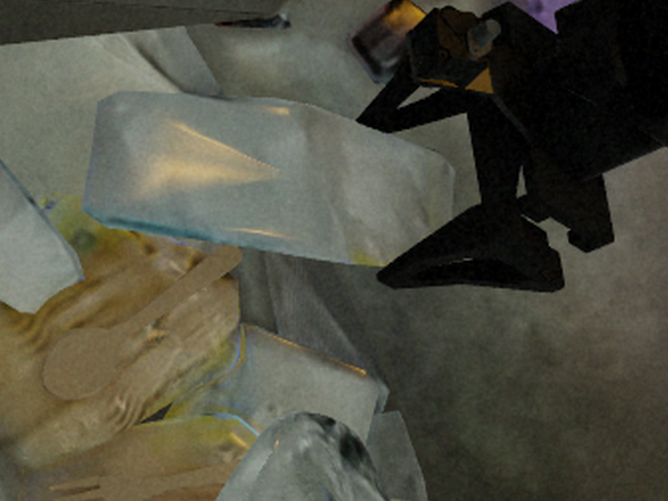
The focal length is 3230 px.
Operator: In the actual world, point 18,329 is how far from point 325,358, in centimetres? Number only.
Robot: 16
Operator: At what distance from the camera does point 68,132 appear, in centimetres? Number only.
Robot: 150
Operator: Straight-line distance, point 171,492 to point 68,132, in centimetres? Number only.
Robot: 17
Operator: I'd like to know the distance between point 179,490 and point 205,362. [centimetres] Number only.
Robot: 6
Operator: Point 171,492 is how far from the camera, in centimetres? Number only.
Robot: 148
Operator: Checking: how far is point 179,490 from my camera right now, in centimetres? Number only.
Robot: 148
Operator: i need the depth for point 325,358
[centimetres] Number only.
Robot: 154
